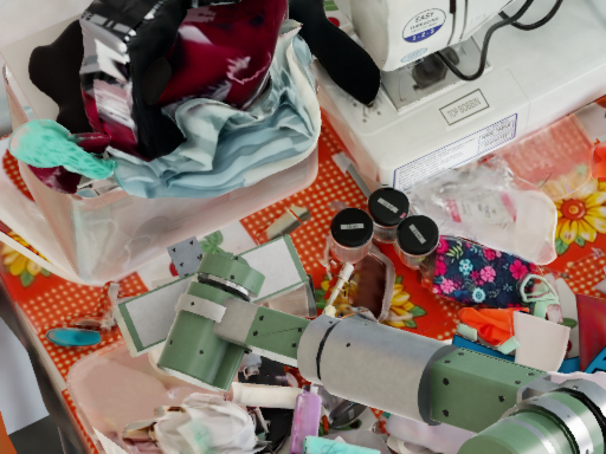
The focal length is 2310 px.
Q1. From the camera, how far is point (481, 395)? (Unit: feet)
A1. approximately 5.2ft

Q2. How far does the camera sit from the dark floral fabric at pixel (472, 285)? (Unit: feet)
A2. approximately 7.3ft

Q3. what depth is the clear plastic packaging at pixel (494, 196) at
(Unit: feet)
A3. approximately 7.4ft

Q4. I wonder if point (253, 14) is further away from the camera than point (175, 343). Write 1 for yes and 0 for no.
A4. 1

Q5. Point (513, 79) — depth? (Unit: feet)
A5. approximately 7.3ft

